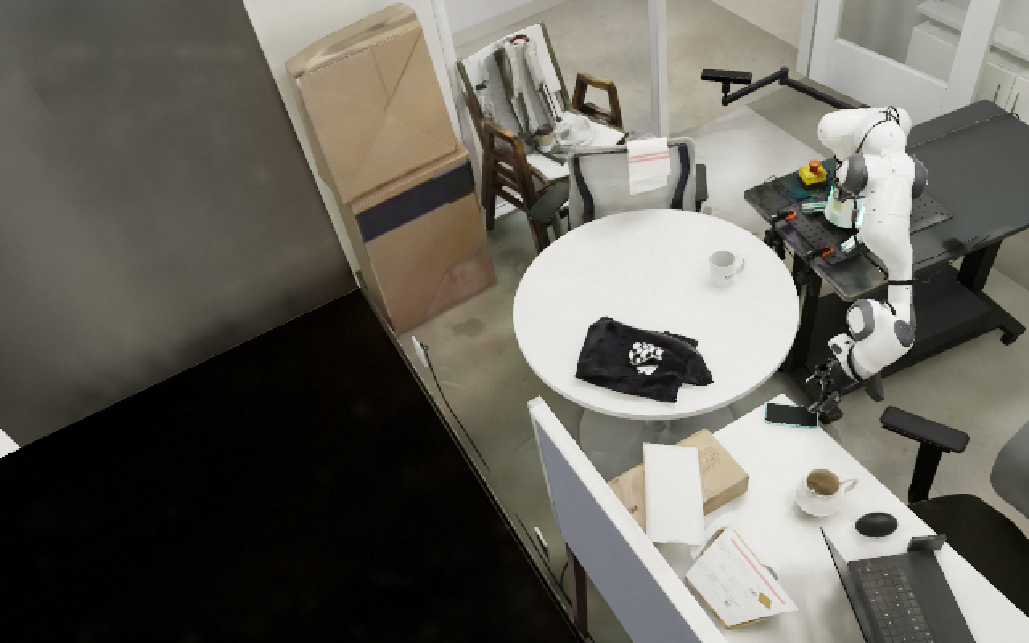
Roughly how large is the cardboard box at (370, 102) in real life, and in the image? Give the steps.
Actual size ≈ 59.2 cm
Edges: (339, 30), (403, 176)
Apparent size = √((403 − 339)² + (176 − 30)²) = 159 px
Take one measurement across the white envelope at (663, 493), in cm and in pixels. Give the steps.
Actual size ≈ 14.2 cm
Edges: (644, 494), (700, 492)
Apparent size = √((700 − 644)² + (494 − 492)²) = 56 px
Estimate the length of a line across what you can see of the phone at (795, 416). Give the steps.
Actual size ≈ 14.1 cm
Edges: (765, 413), (818, 419)
Apparent size = √((818 − 765)² + (419 − 413)²) = 53 px
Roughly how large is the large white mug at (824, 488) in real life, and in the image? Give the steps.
Actual size ≈ 12.0 cm
Edges: (818, 515), (830, 469)
Apparent size = √((830 − 818)² + (515 − 469)²) = 48 px
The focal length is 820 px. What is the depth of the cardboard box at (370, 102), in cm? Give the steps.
Distance from the camera = focal length × actual size / apparent size = 820 × 59.2 / 159 = 305.3 cm
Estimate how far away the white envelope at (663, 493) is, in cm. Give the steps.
Distance from the camera = focal length × actual size / apparent size = 820 × 14.2 / 56 = 207.9 cm
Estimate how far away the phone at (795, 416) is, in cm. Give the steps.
Distance from the camera = focal length × actual size / apparent size = 820 × 14.1 / 53 = 218.2 cm
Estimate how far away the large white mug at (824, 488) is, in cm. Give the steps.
Distance from the camera = focal length × actual size / apparent size = 820 × 12.0 / 48 = 205.0 cm
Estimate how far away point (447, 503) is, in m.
3.140
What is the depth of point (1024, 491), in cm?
212.5
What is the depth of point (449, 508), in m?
3.125
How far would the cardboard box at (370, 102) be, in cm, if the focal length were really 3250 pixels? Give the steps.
Distance from the camera = focal length × actual size / apparent size = 3250 × 59.2 / 159 = 1210.1 cm
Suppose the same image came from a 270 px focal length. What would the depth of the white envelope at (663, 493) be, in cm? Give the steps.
Distance from the camera = focal length × actual size / apparent size = 270 × 14.2 / 56 = 68.5 cm
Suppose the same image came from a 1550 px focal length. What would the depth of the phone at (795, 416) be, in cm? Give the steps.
Distance from the camera = focal length × actual size / apparent size = 1550 × 14.1 / 53 = 412.4 cm
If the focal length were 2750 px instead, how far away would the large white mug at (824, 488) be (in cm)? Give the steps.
Distance from the camera = focal length × actual size / apparent size = 2750 × 12.0 / 48 = 687.5 cm
